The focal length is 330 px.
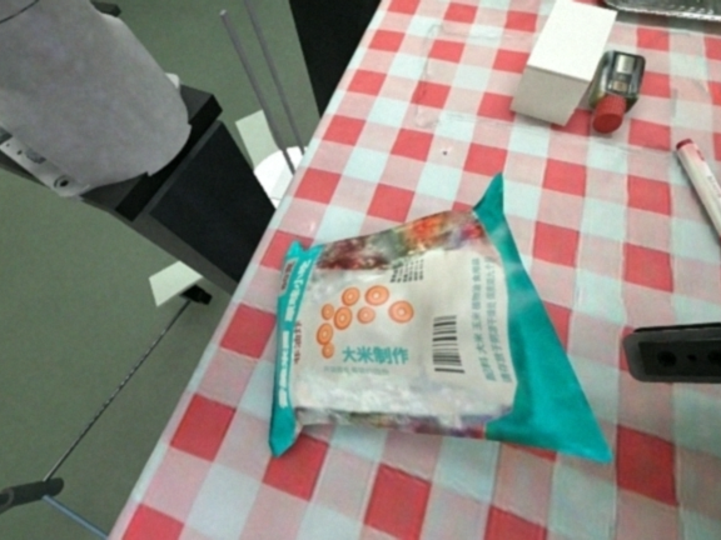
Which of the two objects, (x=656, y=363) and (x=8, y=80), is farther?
(x=8, y=80)

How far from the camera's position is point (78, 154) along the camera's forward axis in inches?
12.62

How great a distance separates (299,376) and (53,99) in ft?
0.983

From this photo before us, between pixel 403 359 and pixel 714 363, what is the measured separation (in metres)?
0.144

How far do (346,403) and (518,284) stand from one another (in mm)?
139

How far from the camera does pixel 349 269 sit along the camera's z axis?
0.252 meters

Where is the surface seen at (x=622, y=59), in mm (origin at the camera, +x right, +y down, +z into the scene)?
(292, -232, 343)

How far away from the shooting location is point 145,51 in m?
0.353

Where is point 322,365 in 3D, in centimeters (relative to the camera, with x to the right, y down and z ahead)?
(-2.5, 6.7, 22.7)

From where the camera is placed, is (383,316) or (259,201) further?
(259,201)

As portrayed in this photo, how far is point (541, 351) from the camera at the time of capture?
173 mm

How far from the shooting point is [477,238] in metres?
0.209

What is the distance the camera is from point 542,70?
12.26 inches

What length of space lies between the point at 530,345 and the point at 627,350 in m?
0.044

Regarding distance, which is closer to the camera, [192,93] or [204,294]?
[192,93]

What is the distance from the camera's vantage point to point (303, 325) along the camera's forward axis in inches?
9.79

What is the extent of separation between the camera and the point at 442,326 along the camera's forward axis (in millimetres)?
197

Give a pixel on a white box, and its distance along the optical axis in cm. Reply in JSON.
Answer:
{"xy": [586, 29], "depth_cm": 32.5}

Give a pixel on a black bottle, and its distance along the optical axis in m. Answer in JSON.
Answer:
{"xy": [625, 70], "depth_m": 0.336}
